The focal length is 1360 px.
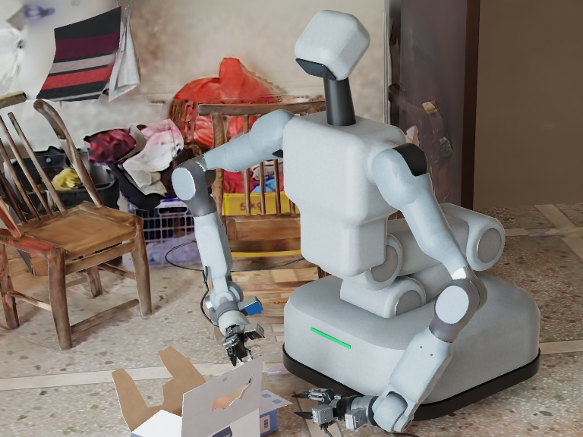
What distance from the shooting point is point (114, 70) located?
4638 millimetres

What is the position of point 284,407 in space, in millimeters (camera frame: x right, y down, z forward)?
(-20, 513, 3694)

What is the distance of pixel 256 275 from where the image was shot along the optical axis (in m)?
4.609

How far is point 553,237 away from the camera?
4927 millimetres

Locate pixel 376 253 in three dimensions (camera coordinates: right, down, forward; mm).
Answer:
(216, 90, 3486)

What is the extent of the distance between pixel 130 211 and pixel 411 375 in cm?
158.6

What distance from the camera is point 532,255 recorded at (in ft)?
15.628

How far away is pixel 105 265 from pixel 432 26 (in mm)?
1302

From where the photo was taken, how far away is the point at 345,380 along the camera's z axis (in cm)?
359.5

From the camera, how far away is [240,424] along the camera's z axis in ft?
10.864

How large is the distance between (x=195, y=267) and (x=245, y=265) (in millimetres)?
680

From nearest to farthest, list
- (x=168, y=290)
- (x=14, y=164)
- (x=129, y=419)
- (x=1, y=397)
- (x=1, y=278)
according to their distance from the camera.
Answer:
(x=129, y=419) < (x=1, y=397) < (x=1, y=278) < (x=168, y=290) < (x=14, y=164)

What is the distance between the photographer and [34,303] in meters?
4.103

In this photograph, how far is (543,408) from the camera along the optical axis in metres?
3.674

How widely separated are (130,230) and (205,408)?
1.116m

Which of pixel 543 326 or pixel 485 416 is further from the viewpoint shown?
pixel 543 326

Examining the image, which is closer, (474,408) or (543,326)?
(474,408)
